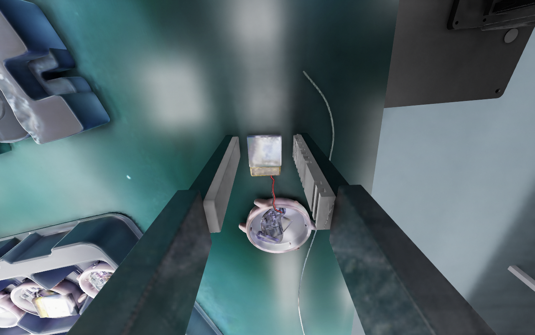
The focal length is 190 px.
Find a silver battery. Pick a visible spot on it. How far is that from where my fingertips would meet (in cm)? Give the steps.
Where the fingertips would meet: at (266, 145), depth ≈ 10.0 cm
Silver battery: at (260, 148), depth ≈ 10.2 cm
Ahead = object depth − fingertip depth = 10.2 − 10.0 = 0.2 cm
Right of the fingertips ≈ -0.4 cm
Down from the fingertips ≈ 0.1 cm
Distance = √(ahead² + right² + down²) = √(0.2² + (-0.4)² + 0.1²) = 0.5 cm
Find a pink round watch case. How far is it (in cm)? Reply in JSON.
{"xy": [294, 215], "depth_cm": 12.4}
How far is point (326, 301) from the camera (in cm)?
18.1
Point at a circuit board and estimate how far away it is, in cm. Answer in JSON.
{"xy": [273, 225], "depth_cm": 12.5}
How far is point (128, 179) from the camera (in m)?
0.114
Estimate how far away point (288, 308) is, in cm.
18.5
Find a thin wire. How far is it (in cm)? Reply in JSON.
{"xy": [330, 114], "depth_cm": 9.6}
